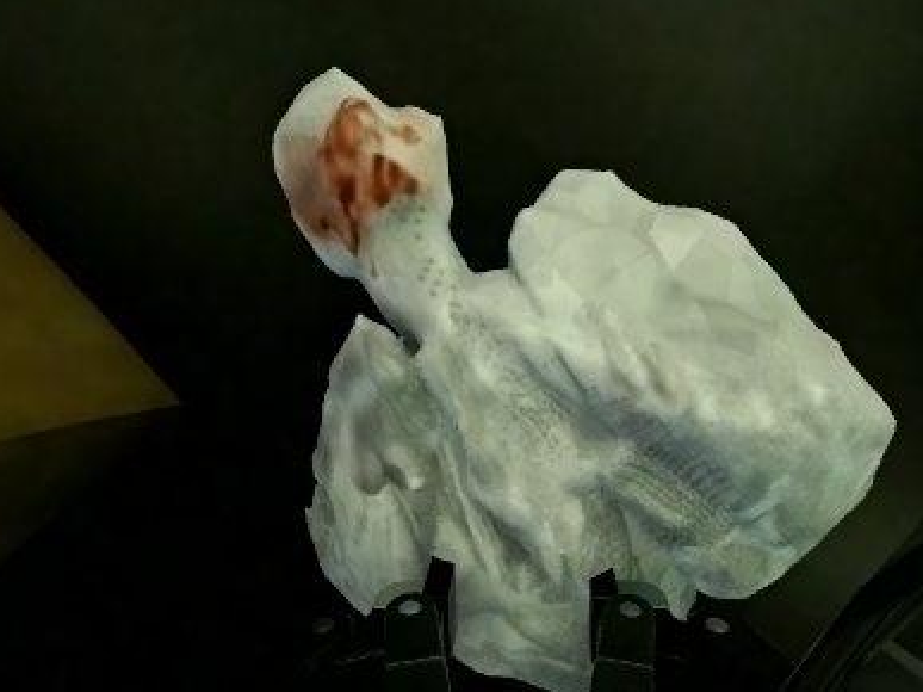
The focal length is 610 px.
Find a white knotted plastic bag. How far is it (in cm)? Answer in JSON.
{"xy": [511, 409], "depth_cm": 14.8}
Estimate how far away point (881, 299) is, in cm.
23.1
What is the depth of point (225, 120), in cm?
22.0
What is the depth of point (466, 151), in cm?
22.1
